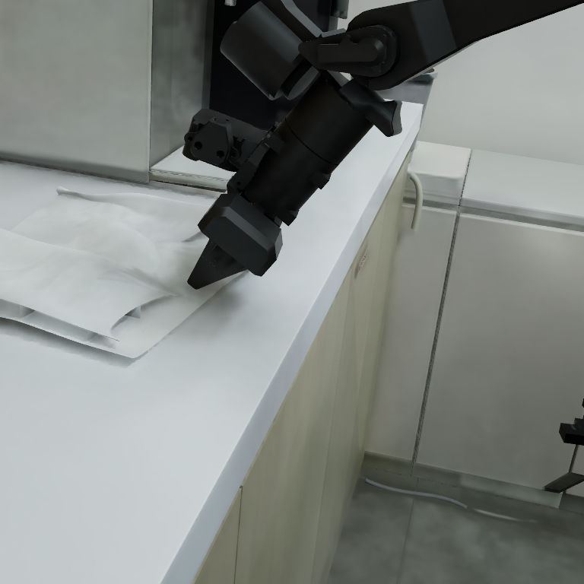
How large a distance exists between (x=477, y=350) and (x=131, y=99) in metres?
1.066

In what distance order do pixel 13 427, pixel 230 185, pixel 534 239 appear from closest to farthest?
pixel 13 427, pixel 230 185, pixel 534 239

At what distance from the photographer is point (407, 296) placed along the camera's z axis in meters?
1.778

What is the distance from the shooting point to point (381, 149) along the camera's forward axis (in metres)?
1.234

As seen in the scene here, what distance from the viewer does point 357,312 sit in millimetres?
1220

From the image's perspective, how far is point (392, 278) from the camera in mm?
1771

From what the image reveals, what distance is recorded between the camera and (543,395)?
1.790 metres

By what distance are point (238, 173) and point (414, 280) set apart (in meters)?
1.125

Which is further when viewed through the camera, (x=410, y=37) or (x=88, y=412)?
(x=410, y=37)

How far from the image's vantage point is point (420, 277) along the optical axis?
69.13 inches

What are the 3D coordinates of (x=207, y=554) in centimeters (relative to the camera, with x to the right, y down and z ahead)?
(-5.7, 17.8, 58.0)

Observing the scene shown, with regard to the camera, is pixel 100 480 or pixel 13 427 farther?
pixel 13 427

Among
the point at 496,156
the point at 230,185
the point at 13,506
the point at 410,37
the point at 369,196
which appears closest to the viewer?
the point at 13,506

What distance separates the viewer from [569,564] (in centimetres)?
173.9

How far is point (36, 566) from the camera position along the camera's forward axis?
430 mm

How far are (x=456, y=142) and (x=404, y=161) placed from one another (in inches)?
21.80

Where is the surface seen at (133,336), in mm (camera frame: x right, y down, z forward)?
(-120, 34, 652)

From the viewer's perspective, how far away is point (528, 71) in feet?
6.390

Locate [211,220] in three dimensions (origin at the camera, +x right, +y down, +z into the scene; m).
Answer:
(-0.059, -0.052, 0.627)

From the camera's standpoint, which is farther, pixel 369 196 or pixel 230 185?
pixel 369 196

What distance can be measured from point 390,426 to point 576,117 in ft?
2.699

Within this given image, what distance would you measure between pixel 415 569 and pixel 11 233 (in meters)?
1.201

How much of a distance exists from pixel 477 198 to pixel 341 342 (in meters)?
0.688
